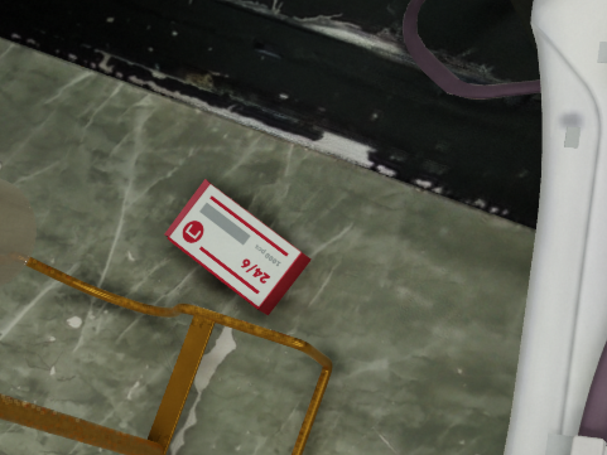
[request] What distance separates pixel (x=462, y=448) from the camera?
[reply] approximately 0.906 meters
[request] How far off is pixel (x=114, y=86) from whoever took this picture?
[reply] approximately 1.017 meters
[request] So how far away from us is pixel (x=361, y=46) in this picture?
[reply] approximately 0.976 meters
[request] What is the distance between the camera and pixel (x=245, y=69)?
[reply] approximately 0.992 meters
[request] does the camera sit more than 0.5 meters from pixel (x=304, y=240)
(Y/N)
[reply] Y
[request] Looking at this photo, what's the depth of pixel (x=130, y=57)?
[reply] approximately 1.015 meters
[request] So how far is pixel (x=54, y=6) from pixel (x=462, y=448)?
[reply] approximately 0.350 meters
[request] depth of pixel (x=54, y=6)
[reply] approximately 1.038 meters
